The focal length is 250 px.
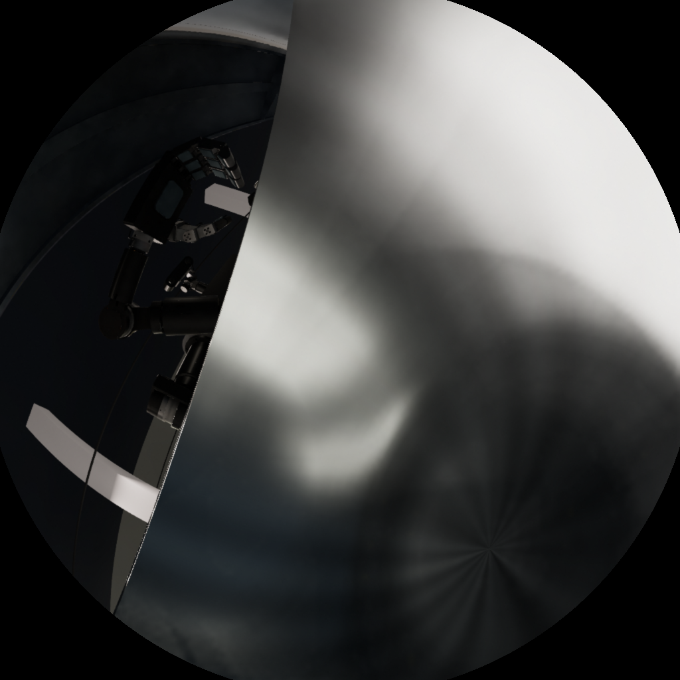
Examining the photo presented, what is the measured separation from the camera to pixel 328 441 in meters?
0.069

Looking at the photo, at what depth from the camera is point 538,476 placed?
0.082 feet

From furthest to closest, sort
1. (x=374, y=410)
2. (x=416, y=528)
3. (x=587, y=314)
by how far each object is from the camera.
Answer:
(x=374, y=410) > (x=416, y=528) > (x=587, y=314)

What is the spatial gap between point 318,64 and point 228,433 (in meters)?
0.099

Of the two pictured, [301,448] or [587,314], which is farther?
[301,448]

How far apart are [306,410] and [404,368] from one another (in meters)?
0.033

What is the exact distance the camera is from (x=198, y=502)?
59mm

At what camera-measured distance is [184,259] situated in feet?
2.470

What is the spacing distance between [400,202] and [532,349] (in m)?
0.036

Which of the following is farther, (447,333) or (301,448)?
(301,448)

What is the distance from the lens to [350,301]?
0.063 meters

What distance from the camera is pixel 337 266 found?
6.0cm

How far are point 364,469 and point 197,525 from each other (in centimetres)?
5.8

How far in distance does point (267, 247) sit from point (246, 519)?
0.083 metres

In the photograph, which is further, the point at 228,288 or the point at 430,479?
the point at 228,288

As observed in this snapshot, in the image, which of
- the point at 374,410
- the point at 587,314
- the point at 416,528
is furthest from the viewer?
the point at 374,410

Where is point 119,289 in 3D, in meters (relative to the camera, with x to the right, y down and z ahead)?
(-0.363, -0.082, 0.282)

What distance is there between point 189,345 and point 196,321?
33.4cm

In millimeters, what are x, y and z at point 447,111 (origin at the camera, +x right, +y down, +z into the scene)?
(15, -32, 21)

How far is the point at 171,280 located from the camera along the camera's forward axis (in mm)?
700

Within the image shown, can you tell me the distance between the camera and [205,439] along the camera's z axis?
7.1 cm

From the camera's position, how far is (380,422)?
0.063 m

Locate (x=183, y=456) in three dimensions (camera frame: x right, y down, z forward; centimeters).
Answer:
(-5.5, 4.1, 6.7)
